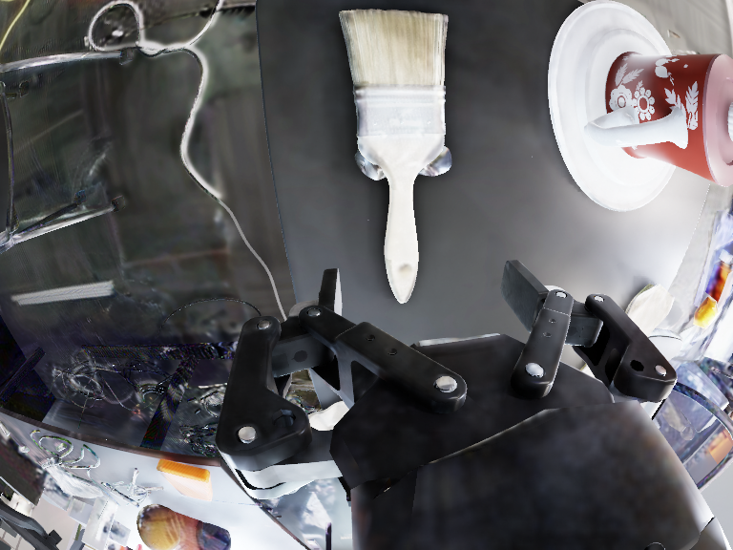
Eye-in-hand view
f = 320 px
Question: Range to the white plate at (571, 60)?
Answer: around 16.5 cm

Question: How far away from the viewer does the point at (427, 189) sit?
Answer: around 21.4 cm

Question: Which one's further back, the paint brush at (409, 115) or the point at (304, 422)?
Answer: the paint brush at (409, 115)

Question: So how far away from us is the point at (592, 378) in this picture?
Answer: around 7.6 cm

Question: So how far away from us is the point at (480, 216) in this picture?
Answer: around 22.6 cm

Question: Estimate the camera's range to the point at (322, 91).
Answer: around 17.8 cm

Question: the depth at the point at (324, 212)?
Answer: around 21.7 cm

